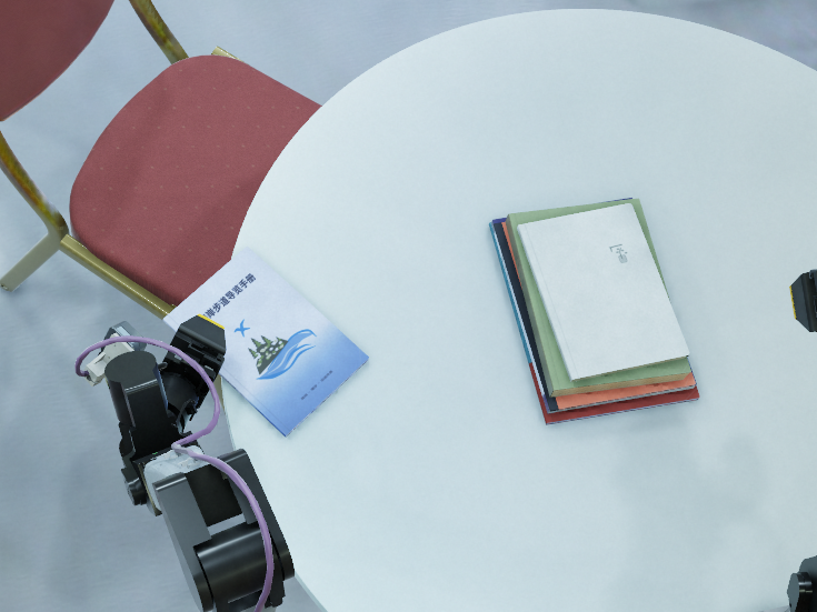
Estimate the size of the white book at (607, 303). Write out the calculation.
Actual span ≈ 21.1 cm
Edge pixels: (576, 213), (630, 369)
Apparent span = sqrt((630 - 576)^2 + (369 - 213)^2) = 165 px
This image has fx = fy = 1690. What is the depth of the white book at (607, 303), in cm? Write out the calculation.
Depth = focal length * actual span / apparent span = 1690 * 21.1 / 165 = 216.1 cm
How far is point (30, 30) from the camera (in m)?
2.379
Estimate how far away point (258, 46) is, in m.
3.162
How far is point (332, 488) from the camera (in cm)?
197.0
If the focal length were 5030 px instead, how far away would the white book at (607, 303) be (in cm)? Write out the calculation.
Depth = focal length * actual span / apparent span = 5030 * 21.1 / 165 = 643.2 cm
